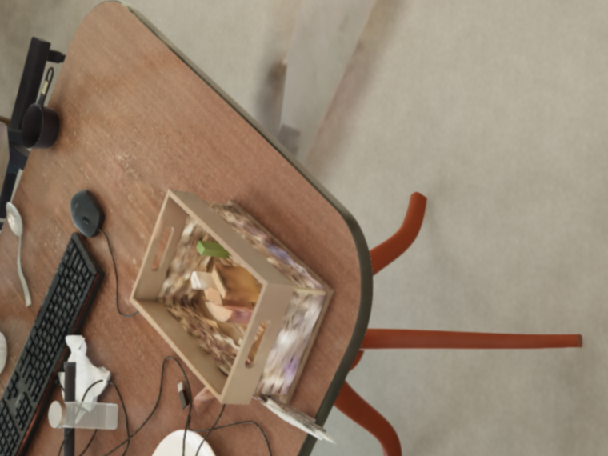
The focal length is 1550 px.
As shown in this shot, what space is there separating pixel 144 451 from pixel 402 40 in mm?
1186

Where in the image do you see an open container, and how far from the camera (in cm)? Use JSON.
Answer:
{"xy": [225, 368], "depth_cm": 225.4}

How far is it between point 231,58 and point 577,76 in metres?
1.138

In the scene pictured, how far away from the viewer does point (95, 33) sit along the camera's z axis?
2797 millimetres

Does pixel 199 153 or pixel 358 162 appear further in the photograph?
pixel 358 162

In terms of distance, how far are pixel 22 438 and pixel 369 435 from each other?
2.596 feet

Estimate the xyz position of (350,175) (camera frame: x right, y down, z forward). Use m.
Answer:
(0.102, -0.115, 3.388)

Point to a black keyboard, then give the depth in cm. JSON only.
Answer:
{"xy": [74, 274], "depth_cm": 272.6}

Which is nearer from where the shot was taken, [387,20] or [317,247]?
[317,247]

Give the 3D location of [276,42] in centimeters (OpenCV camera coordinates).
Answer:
(-6.5, -43.6, 365.4)

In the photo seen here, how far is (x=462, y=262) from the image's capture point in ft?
10.129

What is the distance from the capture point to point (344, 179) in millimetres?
3404

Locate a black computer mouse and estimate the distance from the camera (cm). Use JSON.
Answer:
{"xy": [81, 203], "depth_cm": 271.4}

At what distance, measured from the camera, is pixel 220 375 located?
7.308 ft

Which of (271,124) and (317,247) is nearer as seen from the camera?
(317,247)

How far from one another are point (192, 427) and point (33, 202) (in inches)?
27.28

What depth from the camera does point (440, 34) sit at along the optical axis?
3207 mm

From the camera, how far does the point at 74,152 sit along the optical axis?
9.218 feet

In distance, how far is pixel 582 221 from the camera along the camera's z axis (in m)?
2.848

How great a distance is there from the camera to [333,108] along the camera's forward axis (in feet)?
11.354
